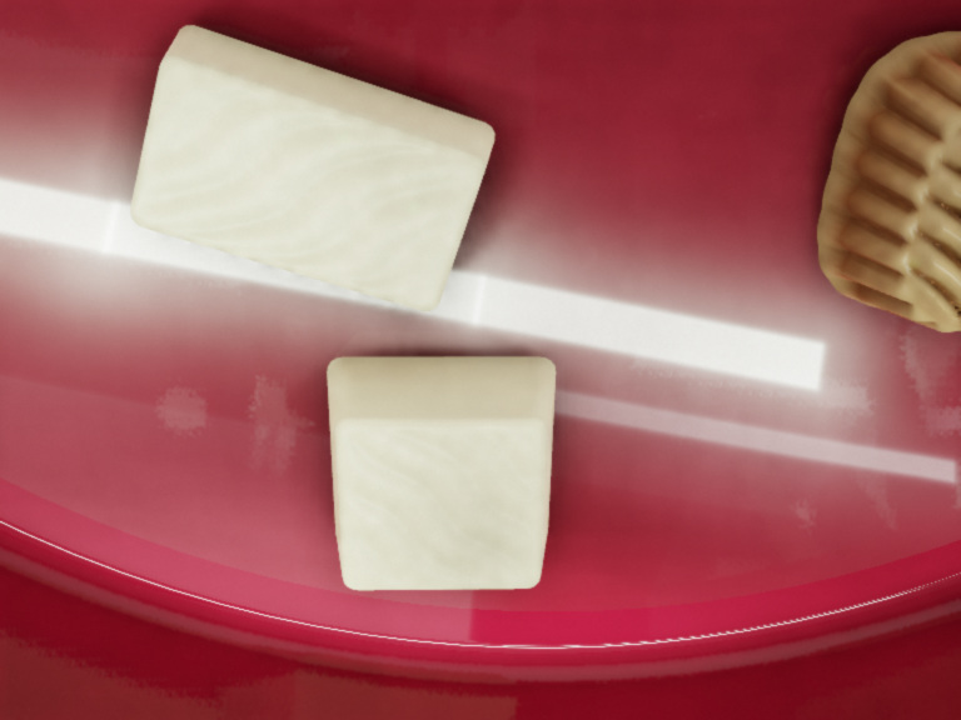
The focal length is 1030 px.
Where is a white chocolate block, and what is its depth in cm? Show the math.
Position in the image: (413, 474)
Opposite edges: (441, 357), (441, 589)
Apparent size = 589 - 357 = 232 px
Physical size ≈ 2.8 cm
Depth = focal length · physical size / apparent size = 1030 · 2.8 / 232 = 12.4 cm
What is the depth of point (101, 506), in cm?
13.2
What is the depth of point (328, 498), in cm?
13.3
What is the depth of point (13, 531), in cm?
13.3
